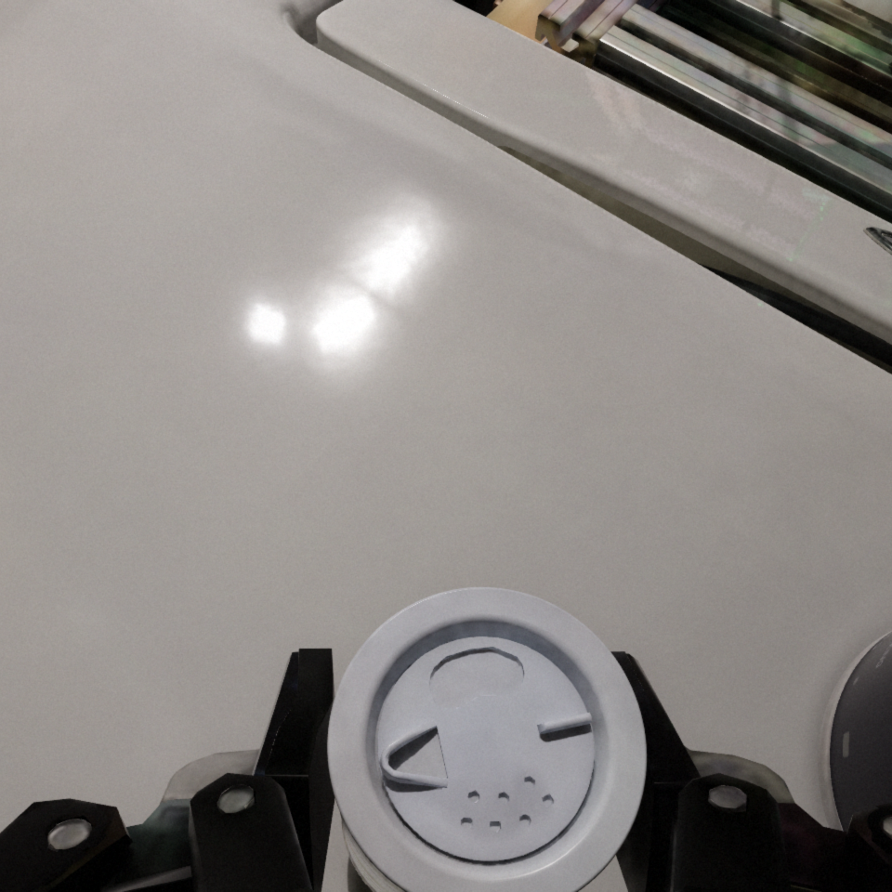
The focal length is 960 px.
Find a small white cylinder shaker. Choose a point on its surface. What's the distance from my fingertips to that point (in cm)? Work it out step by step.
Where the fingertips would meet: pixel (463, 700), depth ≈ 16.2 cm
Small white cylinder shaker: pixel (437, 742), depth ≈ 12.5 cm
Forward = object depth - fingertip depth = 12.5 - 16.2 = -3.7 cm
Right of the fingertips ≈ -0.6 cm
Down from the fingertips ≈ -0.4 cm
Total distance = sqrt(forward^2 + right^2 + down^2) = sqrt((-3.7)^2 + (-0.6)^2 + (-0.4)^2) = 3.8 cm
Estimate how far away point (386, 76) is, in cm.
34.0
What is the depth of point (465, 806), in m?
0.121
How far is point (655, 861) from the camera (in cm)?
12.4
